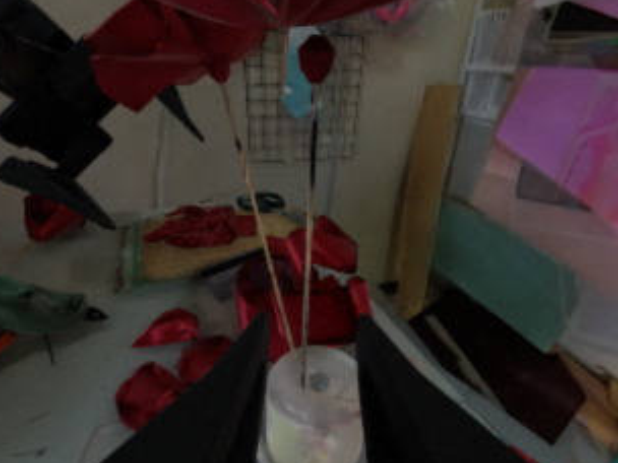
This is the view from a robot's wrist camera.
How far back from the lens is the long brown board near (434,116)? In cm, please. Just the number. 107.9
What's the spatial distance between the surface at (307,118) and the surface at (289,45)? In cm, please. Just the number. 21.4
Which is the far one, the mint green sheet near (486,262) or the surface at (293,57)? mint green sheet near (486,262)
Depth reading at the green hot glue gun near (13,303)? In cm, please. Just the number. 22.8
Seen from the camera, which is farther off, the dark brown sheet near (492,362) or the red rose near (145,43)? dark brown sheet
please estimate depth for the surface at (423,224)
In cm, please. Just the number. 120.9
